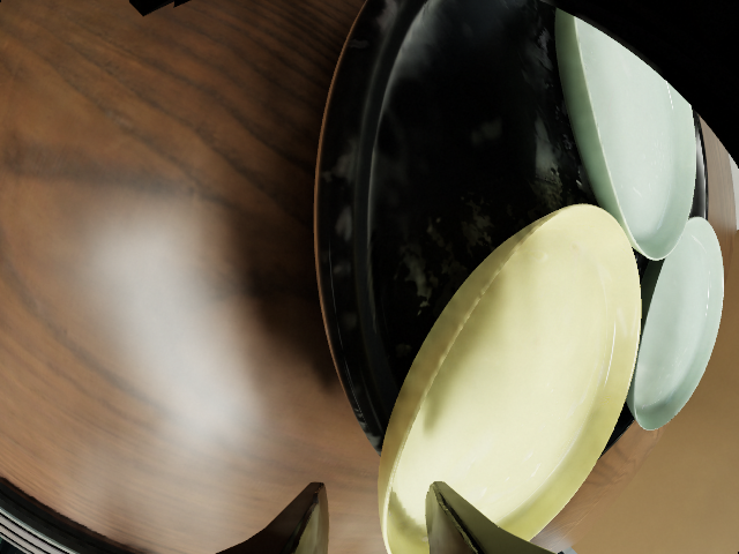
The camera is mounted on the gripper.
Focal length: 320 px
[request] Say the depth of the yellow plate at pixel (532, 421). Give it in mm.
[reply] roughly 129 millimetres
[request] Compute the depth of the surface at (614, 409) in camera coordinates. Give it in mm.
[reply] roughly 152 millimetres
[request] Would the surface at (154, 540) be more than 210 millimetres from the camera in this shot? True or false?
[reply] false
